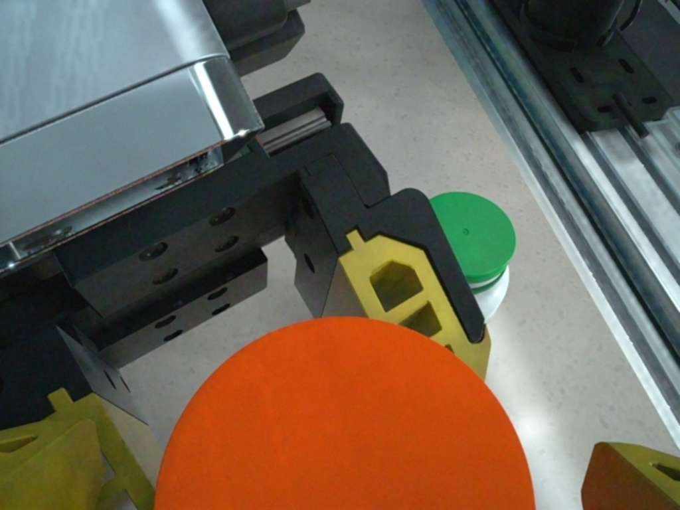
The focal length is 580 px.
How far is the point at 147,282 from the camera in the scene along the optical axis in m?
0.13

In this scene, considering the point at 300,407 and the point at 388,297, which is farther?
the point at 388,297

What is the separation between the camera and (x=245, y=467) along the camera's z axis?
78 millimetres

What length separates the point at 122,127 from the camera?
0.06m

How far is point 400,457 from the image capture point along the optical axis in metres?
0.08

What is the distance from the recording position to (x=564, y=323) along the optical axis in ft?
1.06

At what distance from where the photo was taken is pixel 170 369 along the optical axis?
0.30 metres

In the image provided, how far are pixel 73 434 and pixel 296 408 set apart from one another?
1.32 inches

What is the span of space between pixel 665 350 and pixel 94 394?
1.084 feet

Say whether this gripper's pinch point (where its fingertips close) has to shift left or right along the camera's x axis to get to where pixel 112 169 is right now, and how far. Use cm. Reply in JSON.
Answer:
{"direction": "left", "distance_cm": 2.4}

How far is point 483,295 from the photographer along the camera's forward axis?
22.9 cm

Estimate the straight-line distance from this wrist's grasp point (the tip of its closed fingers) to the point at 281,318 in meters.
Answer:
0.22

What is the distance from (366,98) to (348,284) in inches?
11.97

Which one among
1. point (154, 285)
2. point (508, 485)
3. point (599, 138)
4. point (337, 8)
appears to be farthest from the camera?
point (337, 8)

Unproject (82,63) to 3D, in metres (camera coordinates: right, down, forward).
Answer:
(-0.027, -0.020, 0.060)

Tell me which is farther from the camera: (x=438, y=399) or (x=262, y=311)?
(x=262, y=311)

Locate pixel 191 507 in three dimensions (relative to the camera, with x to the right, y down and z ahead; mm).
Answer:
(-19, 33, 75)

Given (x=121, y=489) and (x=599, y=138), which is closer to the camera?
(x=121, y=489)

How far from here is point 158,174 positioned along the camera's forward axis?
0.10 m

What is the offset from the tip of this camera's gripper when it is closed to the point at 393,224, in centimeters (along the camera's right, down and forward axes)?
(1.2, -4.1, 3.4)

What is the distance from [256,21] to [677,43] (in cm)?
48.5

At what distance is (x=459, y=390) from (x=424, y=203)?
0.06 meters

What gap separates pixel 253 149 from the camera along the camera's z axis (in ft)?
0.42

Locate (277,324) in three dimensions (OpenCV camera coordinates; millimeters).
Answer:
(-34, 38, 313)

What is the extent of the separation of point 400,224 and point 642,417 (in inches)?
9.27

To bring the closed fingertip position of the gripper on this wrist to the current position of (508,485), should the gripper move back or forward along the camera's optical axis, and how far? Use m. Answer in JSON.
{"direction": "back", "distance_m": 0.019}

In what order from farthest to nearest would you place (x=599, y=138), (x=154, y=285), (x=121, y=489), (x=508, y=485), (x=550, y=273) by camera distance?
(x=599, y=138) > (x=550, y=273) > (x=154, y=285) > (x=121, y=489) > (x=508, y=485)
